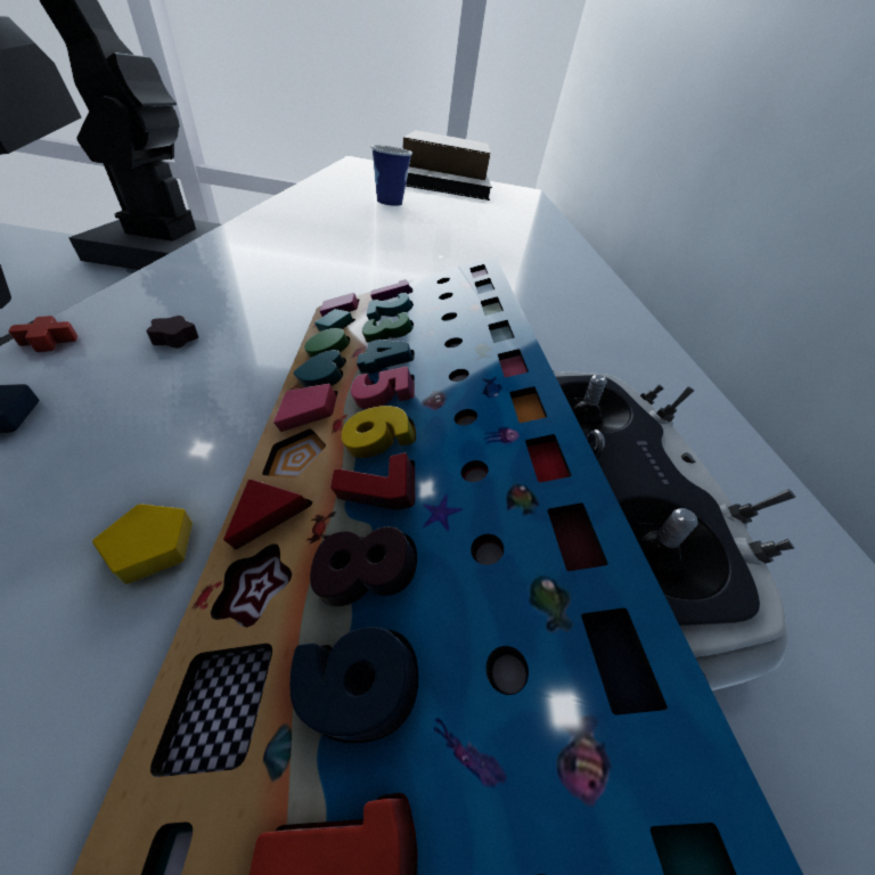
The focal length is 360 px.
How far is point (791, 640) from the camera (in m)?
0.182
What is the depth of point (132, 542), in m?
0.161
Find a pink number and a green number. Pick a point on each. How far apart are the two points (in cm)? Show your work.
Pink number: at (382, 393), depth ~ 20.8 cm
Green number: at (382, 328), depth ~ 26.5 cm
Gap in the image plane ~ 5.5 cm
Depth gap = 26.5 - 20.8 = 5.7 cm
Straight-line distance = sqrt(gap in the image plane**2 + depth gap**2) = sqrt(5.5**2 + 5.7**2) = 7.9 cm
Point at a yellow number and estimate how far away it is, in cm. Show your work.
Location: (391, 423)
Edges: (342, 442), (409, 419)
Size in pixels = sqrt((409 - 342)**2 + (442 - 419)**2) = 71 px
Physical size ~ 3.6 cm
Distance = focal length * physical size / size in pixels = 360 * 3.6 / 71 = 18.3 cm
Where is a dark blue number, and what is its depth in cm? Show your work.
Location: (334, 685)
Edges: (291, 704), (415, 670)
Size in pixels = sqrt((415 - 291)**2 + (704 - 670)**2) = 129 px
Physical size ~ 3.7 cm
Distance = focal length * physical size / size in pixels = 360 * 3.7 / 129 = 10.3 cm
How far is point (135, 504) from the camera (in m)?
0.187
